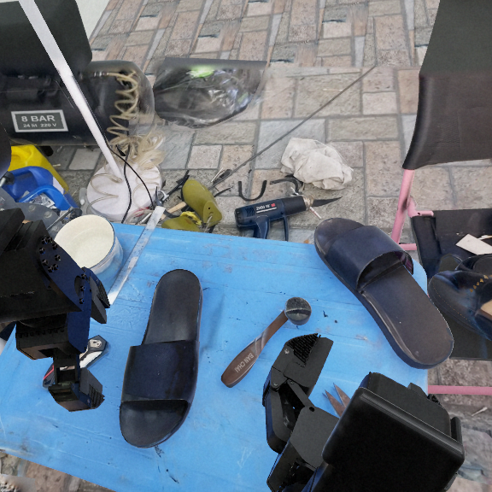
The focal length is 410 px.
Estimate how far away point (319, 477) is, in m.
0.210
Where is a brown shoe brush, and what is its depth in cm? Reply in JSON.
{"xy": [232, 374], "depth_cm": 62.2}
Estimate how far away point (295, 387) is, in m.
0.331
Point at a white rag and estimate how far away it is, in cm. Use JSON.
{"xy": [333, 173], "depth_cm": 136.8}
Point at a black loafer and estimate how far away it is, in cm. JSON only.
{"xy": [450, 289], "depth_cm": 75.3}
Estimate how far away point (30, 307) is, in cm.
37.8
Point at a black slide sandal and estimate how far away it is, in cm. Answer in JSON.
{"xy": [371, 267], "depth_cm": 67.0}
